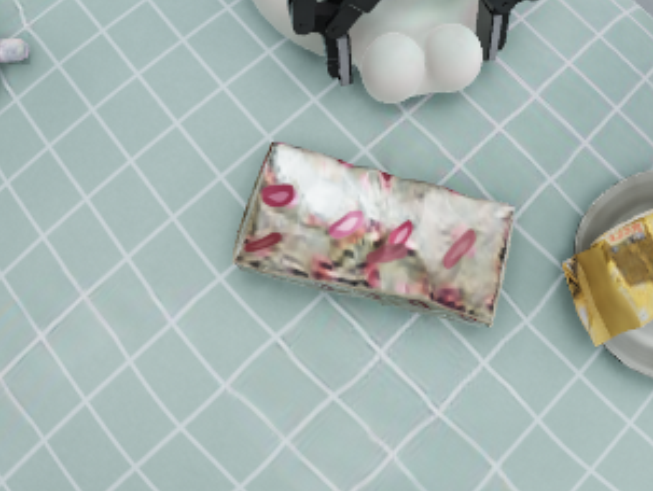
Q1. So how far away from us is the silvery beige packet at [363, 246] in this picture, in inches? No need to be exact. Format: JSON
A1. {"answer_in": 14}

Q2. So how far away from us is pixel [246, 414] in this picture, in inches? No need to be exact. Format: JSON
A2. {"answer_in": 14}

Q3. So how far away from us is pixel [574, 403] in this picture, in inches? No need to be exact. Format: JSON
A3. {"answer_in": 14}

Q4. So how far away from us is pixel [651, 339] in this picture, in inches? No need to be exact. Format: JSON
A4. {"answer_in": 14}

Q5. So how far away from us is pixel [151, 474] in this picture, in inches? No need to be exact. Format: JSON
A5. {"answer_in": 14}

